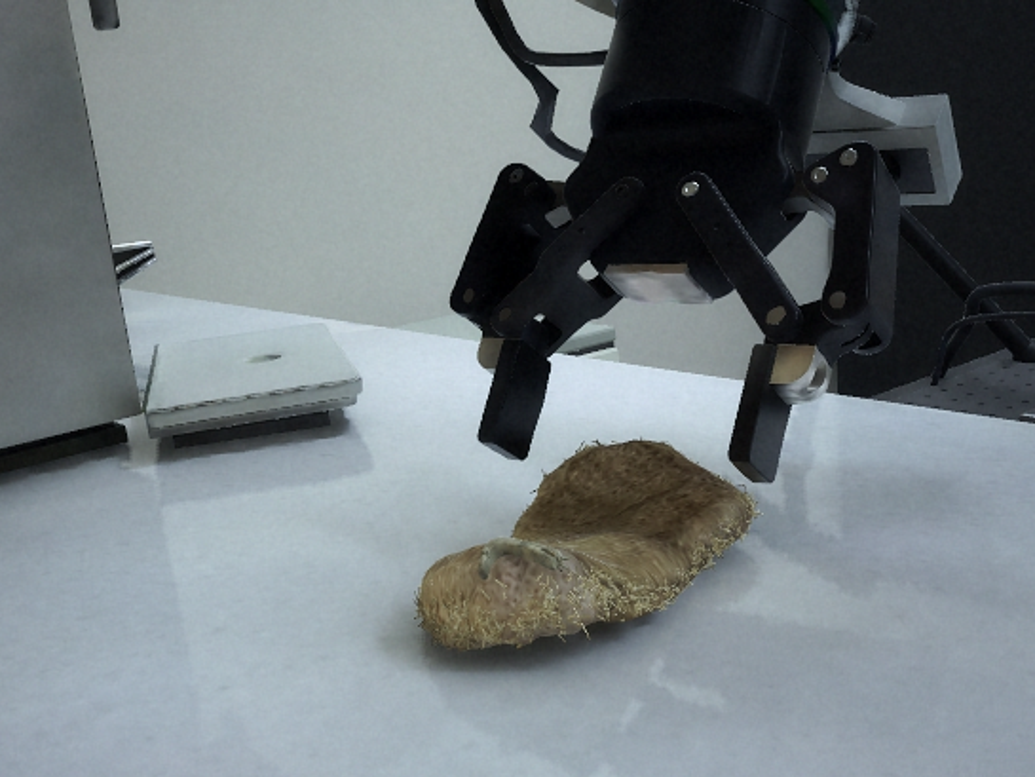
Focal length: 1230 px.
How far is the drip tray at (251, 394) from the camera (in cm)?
57.5
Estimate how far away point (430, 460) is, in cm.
52.4
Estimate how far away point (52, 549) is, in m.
0.450
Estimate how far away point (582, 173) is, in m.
0.420
